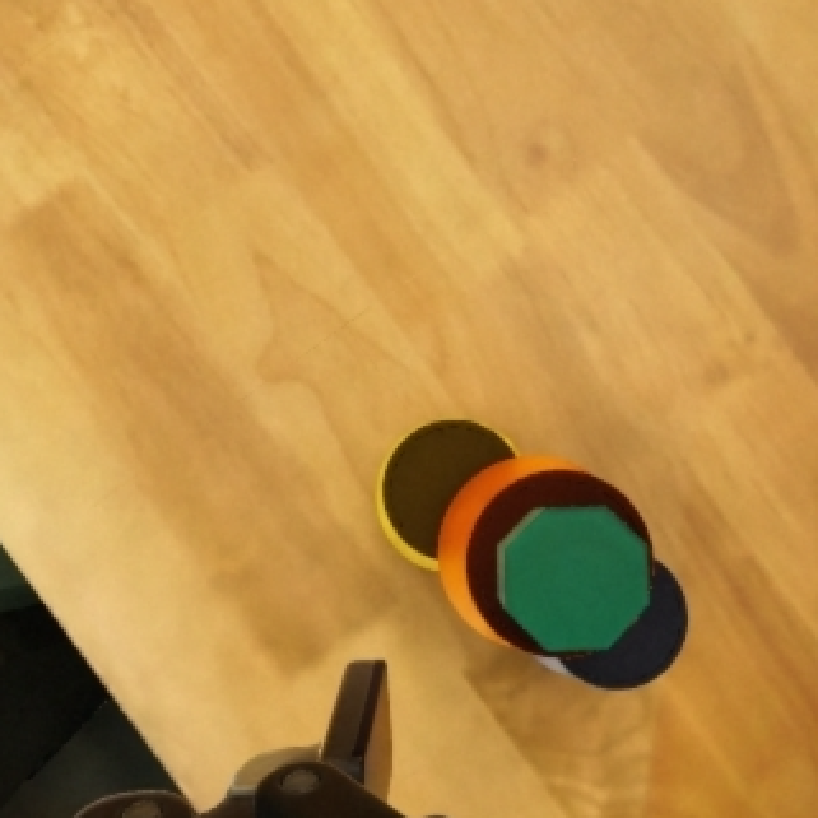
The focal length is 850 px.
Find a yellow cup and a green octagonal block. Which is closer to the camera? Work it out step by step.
Yellow cup: pixel (439, 457), depth ~ 34.3 cm
Green octagonal block: pixel (587, 559), depth ~ 22.1 cm
Compare the depths: 22.1 < 34.3
Answer: green octagonal block
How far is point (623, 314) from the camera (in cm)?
42.9
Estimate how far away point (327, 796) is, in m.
0.104
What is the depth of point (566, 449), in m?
0.428
